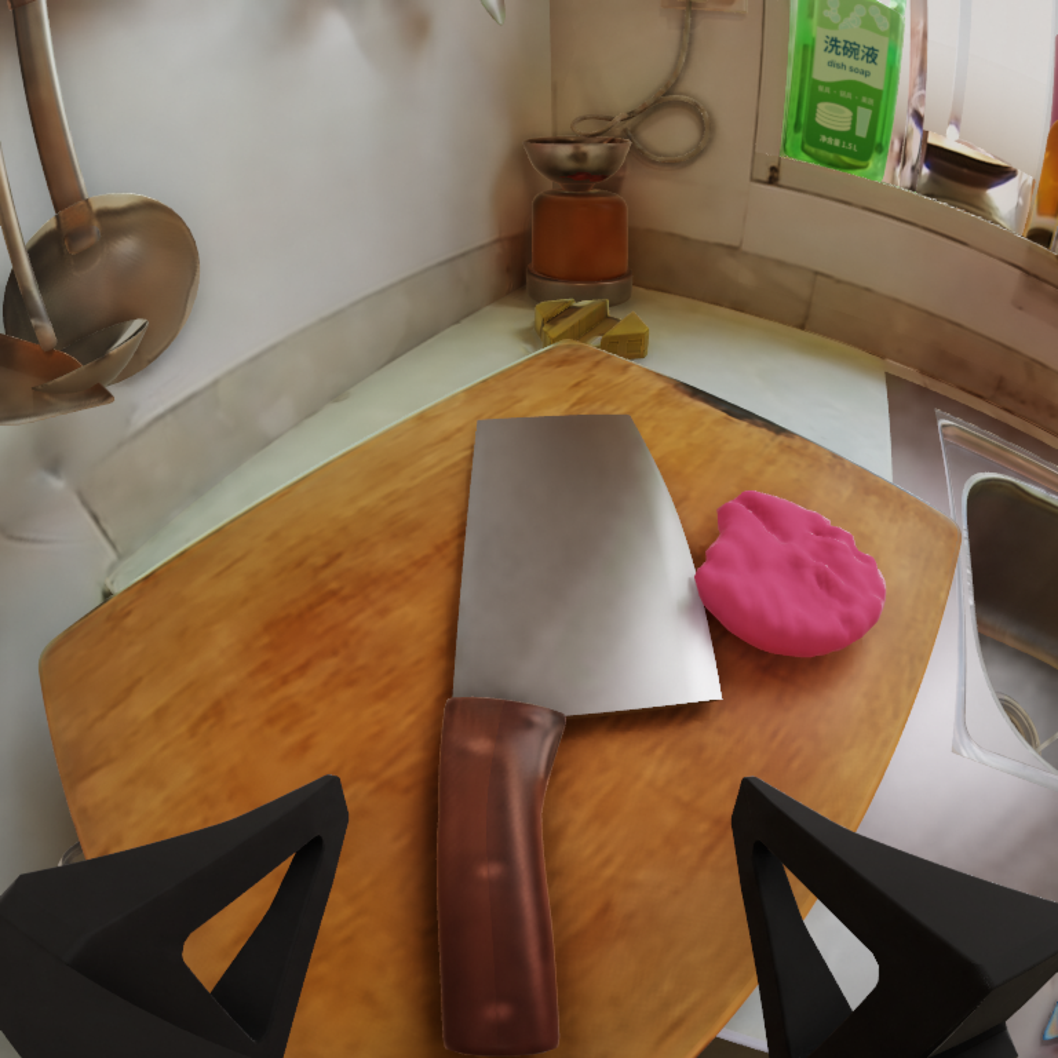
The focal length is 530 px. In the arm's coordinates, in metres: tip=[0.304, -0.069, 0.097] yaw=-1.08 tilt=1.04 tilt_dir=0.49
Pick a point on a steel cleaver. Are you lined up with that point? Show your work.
Steel cleaver: pixel (608, 627)
Where the gripper would land if lowered vertically: (539, 846)
Error right in the picture: about 0.022 m
Error up in the picture: about 0.084 m
Picture right, in the arm's axes = (cos(yaw), sin(yaw)) = (cos(-1.08), sin(-1.08)) = (0.471, -0.882)
Picture up, in the arm's axes = (-sin(yaw), cos(yaw)) = (0.882, 0.471)
Move = error right * picture right + error up * picture up = 0.022 * (0.471, -0.882) + 0.084 * (0.882, 0.471) = (0.084, 0.020) m
Goal = tip + move = (0.304, -0.069) + (0.084, 0.020) = (0.388, -0.049) m
Distance to move = sqrt(0.084^2 + 0.020^2) = 0.086 m
Lined up (within 0.02 m)? 0.086 >= 0.02, so no
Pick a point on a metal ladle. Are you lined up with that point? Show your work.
Metal ladle: pixel (104, 343)
Where the gripper would land if lowered vertically: (539, 846)
Error right in the picture: about -0.228 m
Error up in the picture: about 0.166 m
Picture right, in the arm's axes = (cos(yaw), sin(yaw)) = (cos(-1.08), sin(-1.08)) = (0.471, -0.882)
Picture up, in the arm's axes = (-sin(yaw), cos(yaw)) = (0.882, 0.471)
Move = error right * picture right + error up * picture up = -0.228 * (0.471, -0.882) + 0.166 * (0.882, 0.471) = (0.039, 0.279) m
Goal = tip + move = (0.304, -0.069) + (0.039, 0.279) = (0.343, 0.210) m
Distance to move = sqrt(0.039^2 + 0.279^2) = 0.282 m
Lined up (within 0.02 m)? 0.282 >= 0.02, so no
